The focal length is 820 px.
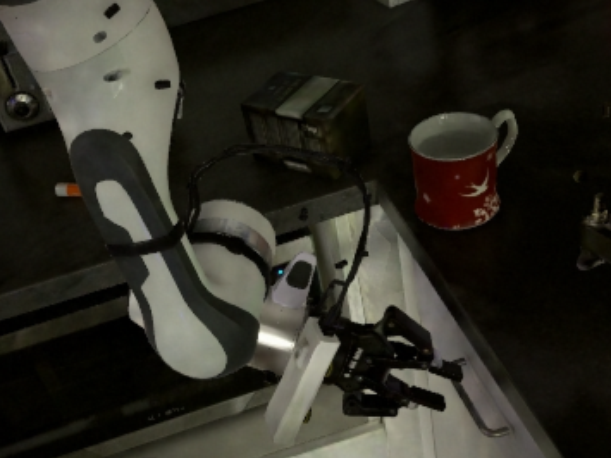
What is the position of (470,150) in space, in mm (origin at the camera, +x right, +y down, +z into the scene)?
(183, -87, 934)

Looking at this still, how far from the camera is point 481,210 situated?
35.39 inches

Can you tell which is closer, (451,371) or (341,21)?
(451,371)

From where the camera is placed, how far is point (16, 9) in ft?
1.801

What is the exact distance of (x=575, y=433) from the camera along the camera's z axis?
0.683m

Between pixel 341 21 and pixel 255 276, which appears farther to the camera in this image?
pixel 341 21

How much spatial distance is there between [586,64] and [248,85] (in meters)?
0.474

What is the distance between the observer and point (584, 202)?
2.978ft

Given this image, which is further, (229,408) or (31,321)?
(229,408)

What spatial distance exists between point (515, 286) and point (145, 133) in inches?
16.15

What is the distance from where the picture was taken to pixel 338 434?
131.8cm

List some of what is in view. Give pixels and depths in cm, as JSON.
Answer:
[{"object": "red cup", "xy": [453, 169], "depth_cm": 85.7}]

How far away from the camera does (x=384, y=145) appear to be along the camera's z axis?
105.8cm

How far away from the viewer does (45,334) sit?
1157 millimetres

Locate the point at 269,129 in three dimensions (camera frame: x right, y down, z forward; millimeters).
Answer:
(-46, -124, 1027)

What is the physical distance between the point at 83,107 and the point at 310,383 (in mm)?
334

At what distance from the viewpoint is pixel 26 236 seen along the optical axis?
1.030 metres

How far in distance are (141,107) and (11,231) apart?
519 mm
